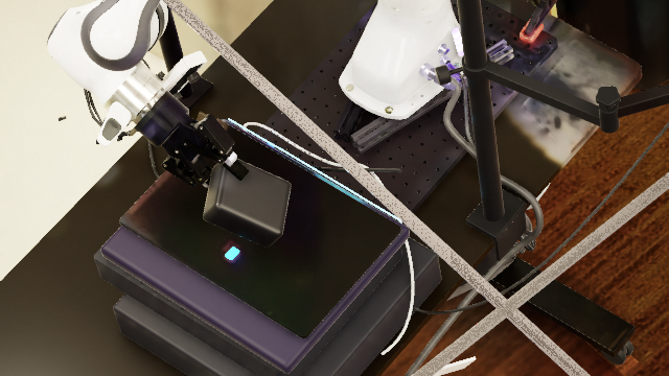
Question: What's the camera's distance to the rounded rectangular box at 228,201, in cm? Answer in a sentence.
Answer: From the lens, the rounded rectangular box at 228,201 is about 395 centimeters away.

Question: Tell me if point 138,328 is beyond 200 centimeters from the camera. Reply YES or NO.
Answer: YES.

Question: Is point 129,300 more remote from the camera than point 658,174? Reply YES or NO.
Answer: NO.

Question: Please estimate how far the rounded rectangular box at 228,201 lies from the clamp at 547,5. I need it in cm. Answer in a sentence.
Answer: The rounded rectangular box at 228,201 and the clamp at 547,5 sit about 77 centimeters from each other.

Question: Could you estimate how far the clamp at 547,5 is from the camera, in cm? Answer in a sentence.
Answer: In this image, the depth of the clamp at 547,5 is roughly 444 centimeters.

